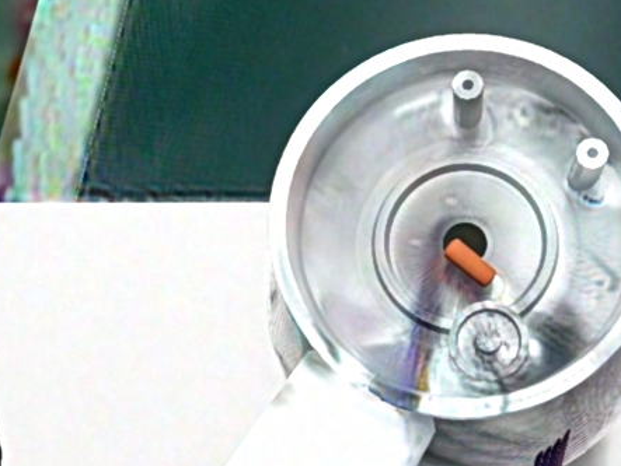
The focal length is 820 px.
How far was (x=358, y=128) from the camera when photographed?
18.6cm

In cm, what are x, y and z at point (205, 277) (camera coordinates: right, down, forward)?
(-3.8, 1.7, 31.1)

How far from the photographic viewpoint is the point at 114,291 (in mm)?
315

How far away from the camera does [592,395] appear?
17.8 cm

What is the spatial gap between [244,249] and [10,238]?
88mm

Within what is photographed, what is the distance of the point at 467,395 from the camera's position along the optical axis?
0.538ft

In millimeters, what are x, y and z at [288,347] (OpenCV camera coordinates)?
(-5, 28, 201)

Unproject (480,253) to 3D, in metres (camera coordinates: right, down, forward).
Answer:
(0.038, 0.005, 0.181)

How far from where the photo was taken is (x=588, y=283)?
171 mm

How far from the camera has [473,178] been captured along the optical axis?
185mm

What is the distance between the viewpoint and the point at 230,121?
332mm

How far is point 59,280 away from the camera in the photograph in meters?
0.320

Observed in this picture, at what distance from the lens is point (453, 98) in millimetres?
179

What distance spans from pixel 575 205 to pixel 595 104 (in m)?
0.023
